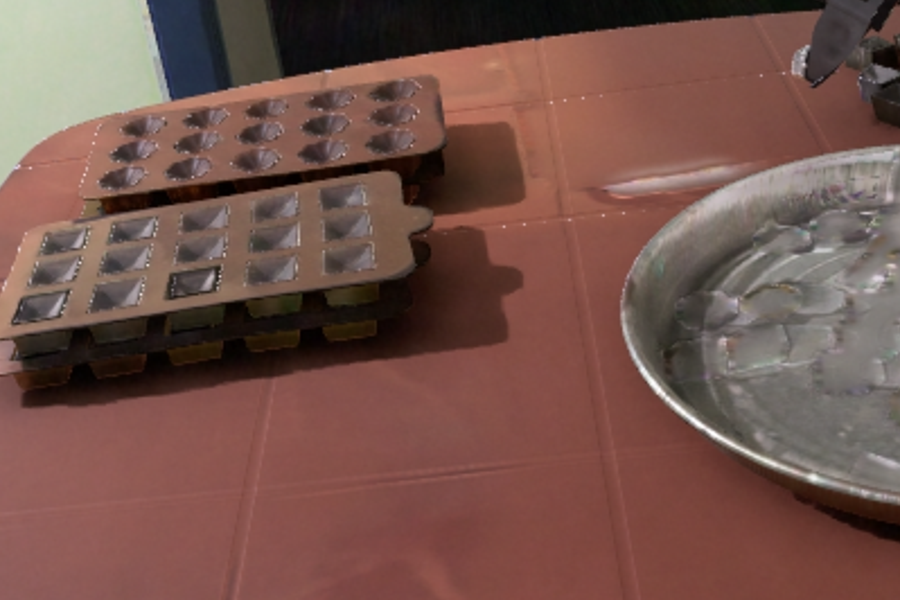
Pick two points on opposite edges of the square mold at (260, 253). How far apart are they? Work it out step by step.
Real size: about 21.9 cm
Endpoints: (0, 295), (432, 227)
Size in pixels = sqrt((432 - 0)^2 + (295 - 227)^2) = 437 px
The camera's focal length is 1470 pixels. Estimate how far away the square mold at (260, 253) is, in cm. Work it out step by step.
Distance = focal length * real size / size in pixels = 1470 * 21.9 / 437 = 73.7 cm
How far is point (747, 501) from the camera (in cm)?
56.8
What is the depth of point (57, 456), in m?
0.661
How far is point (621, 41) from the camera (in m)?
1.015
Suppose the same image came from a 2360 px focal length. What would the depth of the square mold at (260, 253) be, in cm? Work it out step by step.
Distance = focal length * real size / size in pixels = 2360 * 21.9 / 437 = 118.3 cm
